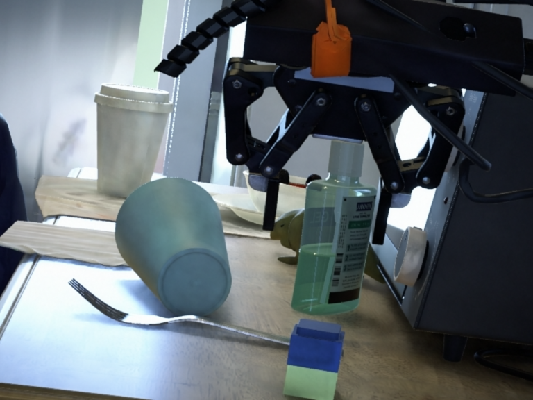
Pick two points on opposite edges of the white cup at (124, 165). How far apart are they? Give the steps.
Real size: about 10.0 cm
Edge pixels: (121, 197), (132, 109)
Apparent size = sqrt((132 - 121)^2 + (197 - 109)^2) = 89 px
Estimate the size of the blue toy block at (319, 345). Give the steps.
Real size: about 3.2 cm
Edge pixels: (290, 340), (342, 349)
Apparent size = sqrt((342 - 290)^2 + (349 - 340)^2) = 53 px
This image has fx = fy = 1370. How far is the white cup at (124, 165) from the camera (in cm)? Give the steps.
Depth = focal length * real size / apparent size = 1370 * 10.0 / 89 = 153.9 cm
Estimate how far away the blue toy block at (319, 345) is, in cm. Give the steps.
Depth = focal length * real size / apparent size = 1370 * 3.2 / 53 = 82.7 cm
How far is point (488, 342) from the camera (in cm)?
107.9
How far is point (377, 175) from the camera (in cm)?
265.4
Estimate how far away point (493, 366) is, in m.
0.987
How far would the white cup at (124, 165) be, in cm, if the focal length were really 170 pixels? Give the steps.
Depth = focal length * real size / apparent size = 170 * 10.0 / 89 = 19.1 cm
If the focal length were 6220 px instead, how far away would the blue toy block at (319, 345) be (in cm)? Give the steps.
Depth = focal length * real size / apparent size = 6220 * 3.2 / 53 = 375.5 cm
